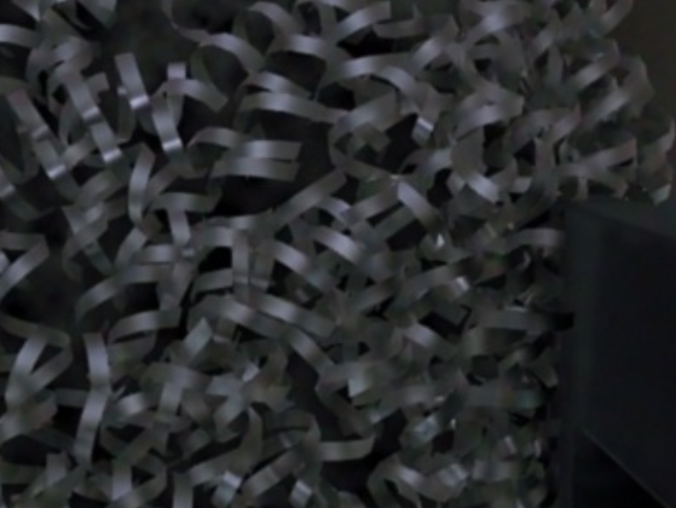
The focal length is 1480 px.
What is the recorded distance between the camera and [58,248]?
0.225 feet

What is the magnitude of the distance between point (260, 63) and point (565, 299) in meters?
0.018

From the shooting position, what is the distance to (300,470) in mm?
67

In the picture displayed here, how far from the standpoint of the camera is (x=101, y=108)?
2.74 inches

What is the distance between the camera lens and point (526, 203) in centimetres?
6.9

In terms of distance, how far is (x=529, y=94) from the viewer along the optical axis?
7.2 centimetres

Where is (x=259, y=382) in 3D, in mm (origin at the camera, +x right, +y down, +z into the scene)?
(-3, 6, 64)

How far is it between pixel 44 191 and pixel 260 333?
0.042 feet

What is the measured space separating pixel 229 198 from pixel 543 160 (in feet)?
0.048

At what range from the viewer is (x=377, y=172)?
6.8cm

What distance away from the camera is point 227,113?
6.9 centimetres

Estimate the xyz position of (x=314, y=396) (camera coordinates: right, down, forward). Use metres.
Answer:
(-0.001, 0.007, 0.068)

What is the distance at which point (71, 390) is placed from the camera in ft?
0.215

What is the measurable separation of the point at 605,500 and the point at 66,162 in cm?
2.9

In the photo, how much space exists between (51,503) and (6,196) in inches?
0.54

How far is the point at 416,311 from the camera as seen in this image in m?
0.067

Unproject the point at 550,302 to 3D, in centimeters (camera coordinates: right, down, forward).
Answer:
(1.0, 0.2, 7.3)
